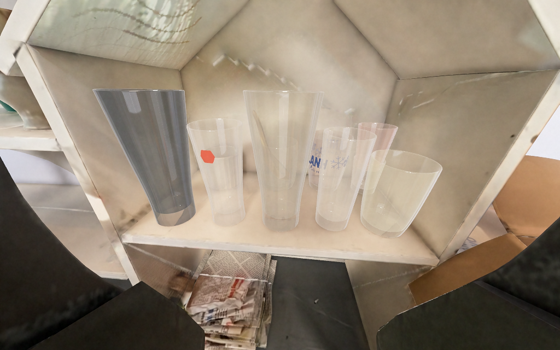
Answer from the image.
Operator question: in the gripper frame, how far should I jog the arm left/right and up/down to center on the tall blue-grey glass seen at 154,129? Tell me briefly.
The gripper should go 13.5 centimetres left and 12.1 centimetres up.

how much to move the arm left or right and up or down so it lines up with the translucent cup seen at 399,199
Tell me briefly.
13.3 centimetres right and 4.8 centimetres up should do it.

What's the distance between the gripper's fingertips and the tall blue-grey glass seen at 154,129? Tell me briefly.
About 20.8 centimetres from the tall blue-grey glass seen at 154,129.

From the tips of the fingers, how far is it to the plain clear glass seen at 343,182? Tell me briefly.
16.2 centimetres from the fingertips.

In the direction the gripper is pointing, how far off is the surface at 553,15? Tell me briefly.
Looks like 2.3 centimetres.

